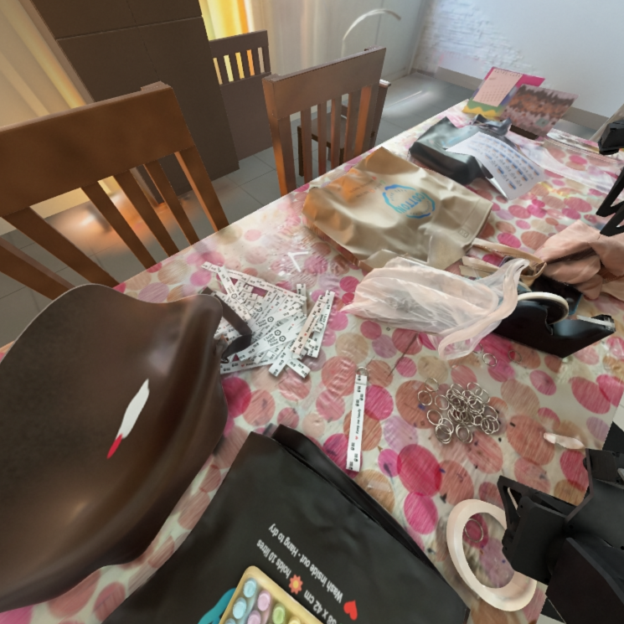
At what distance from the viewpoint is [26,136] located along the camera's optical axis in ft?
1.08

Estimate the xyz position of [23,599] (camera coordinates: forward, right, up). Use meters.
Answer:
(0.242, -0.310, -0.307)

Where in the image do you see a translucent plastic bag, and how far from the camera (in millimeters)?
(420, 301), 398 millimeters

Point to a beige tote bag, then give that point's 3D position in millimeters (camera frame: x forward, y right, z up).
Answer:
[363, 207], at (565, 129, 262)

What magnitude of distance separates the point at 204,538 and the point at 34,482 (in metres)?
0.22

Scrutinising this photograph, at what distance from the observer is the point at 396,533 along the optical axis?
0.985 feet

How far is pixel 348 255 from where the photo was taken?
1.769 feet

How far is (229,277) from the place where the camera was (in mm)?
513

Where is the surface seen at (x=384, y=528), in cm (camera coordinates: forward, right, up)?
(30.0, 9.5, -28.4)

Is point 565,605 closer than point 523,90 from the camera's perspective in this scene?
Yes

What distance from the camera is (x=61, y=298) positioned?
0.23 m

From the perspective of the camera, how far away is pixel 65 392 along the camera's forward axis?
7.29 inches

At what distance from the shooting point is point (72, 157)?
0.37 m

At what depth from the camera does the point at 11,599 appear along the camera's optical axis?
8.93 inches

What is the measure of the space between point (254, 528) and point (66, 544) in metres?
0.19

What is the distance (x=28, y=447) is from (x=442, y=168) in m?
0.98

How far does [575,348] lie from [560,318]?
0.232 ft

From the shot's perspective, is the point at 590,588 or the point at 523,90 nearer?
the point at 590,588

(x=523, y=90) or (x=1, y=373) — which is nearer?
(x=1, y=373)

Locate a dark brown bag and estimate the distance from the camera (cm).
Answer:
(120,402), 20.0 cm

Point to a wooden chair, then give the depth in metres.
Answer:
(153, 116), 0.407 metres
